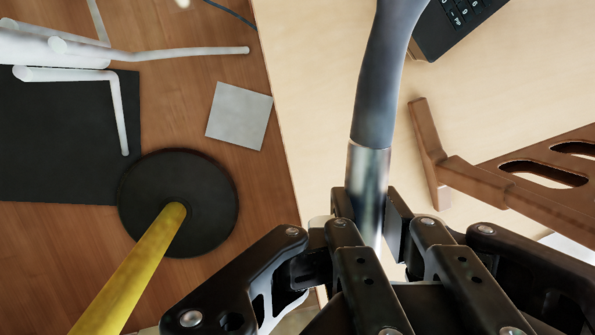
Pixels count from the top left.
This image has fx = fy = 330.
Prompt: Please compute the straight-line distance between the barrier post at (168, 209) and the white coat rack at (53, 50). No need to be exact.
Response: 22 inches

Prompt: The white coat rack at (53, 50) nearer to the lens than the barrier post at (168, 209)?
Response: yes

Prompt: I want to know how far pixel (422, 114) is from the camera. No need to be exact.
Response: 9 inches

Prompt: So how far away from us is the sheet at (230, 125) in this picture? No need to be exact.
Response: 38 inches

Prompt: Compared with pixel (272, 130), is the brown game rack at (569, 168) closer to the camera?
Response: yes

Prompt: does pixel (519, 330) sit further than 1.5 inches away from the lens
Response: yes

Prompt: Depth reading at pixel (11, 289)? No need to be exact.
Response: 41 inches

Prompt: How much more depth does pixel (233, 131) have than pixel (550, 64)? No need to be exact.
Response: 28 inches

